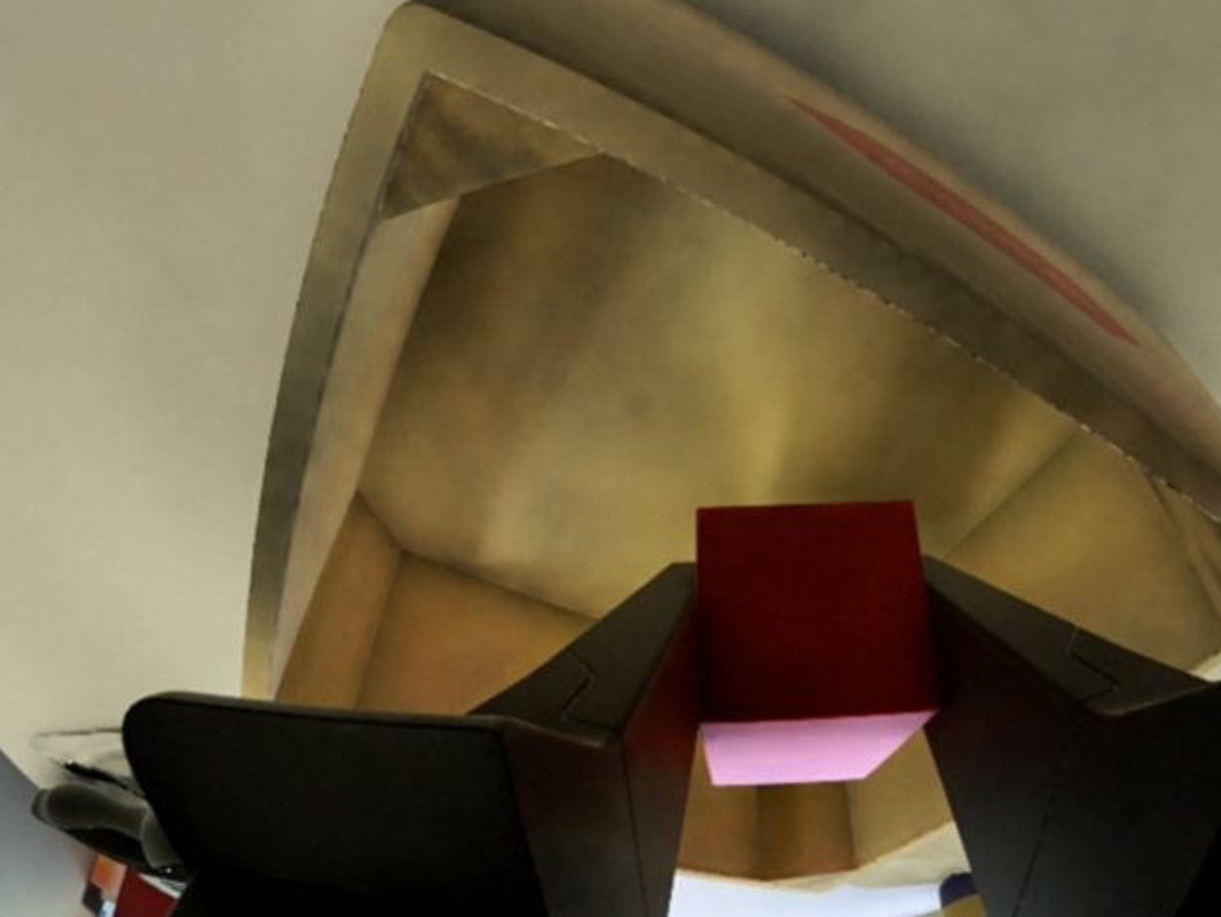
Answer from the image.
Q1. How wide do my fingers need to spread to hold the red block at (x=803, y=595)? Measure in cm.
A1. 2.9 centimetres

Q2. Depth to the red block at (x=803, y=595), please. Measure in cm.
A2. 9.4 centimetres

